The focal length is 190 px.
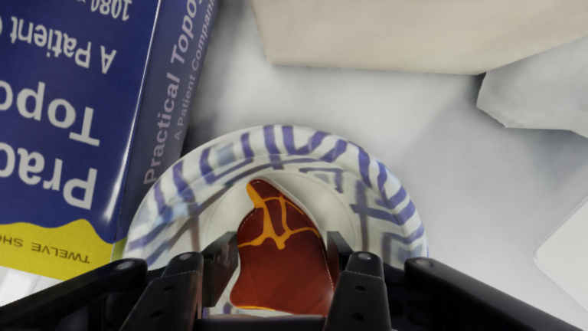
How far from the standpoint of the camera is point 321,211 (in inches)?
4.95

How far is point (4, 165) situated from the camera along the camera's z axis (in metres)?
0.078

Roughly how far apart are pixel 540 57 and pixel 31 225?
10.59 inches

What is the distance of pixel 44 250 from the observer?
0.084 metres

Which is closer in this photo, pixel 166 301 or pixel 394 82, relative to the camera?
pixel 166 301

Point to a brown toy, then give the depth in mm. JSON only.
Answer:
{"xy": [283, 285], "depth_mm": 110}

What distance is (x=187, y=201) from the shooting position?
9.9 cm

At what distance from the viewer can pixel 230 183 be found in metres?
0.115

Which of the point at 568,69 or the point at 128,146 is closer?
the point at 128,146

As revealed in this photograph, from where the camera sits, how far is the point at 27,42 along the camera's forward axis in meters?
0.072

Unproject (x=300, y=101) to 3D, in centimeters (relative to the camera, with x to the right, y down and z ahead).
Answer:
(0.4, -4.1, 11.8)

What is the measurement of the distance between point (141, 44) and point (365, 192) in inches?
4.60

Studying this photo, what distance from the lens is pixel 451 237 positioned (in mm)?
131

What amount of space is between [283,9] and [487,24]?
0.250 ft

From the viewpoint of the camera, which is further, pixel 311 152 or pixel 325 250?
pixel 325 250

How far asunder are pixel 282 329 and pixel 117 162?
0.090m

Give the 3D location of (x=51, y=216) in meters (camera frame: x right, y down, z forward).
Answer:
(-0.106, 0.022, 0.082)

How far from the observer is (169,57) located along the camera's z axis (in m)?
0.084
